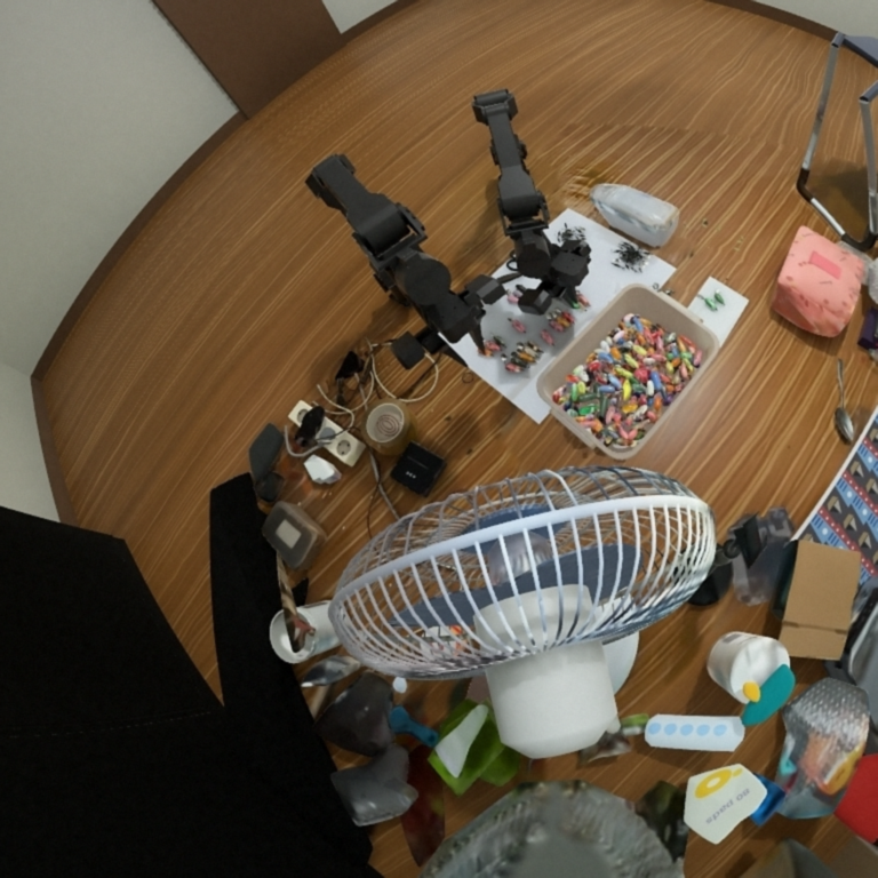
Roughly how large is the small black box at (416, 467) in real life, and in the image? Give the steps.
True size ≈ 8.7 cm
Opposite edges: (400, 457), (437, 481)
Apparent size = √((437 - 400)² + (481 - 457)²) = 44 px
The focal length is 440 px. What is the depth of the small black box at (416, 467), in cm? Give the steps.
Depth = focal length · true size / apparent size = 440 · 8.7 / 44 = 87.0 cm
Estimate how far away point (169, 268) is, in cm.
149.8
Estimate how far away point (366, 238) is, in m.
0.515
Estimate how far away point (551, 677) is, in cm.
30.1
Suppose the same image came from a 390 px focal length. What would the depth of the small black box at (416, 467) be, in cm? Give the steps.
Depth = focal length · true size / apparent size = 390 · 8.7 / 44 = 77.1 cm
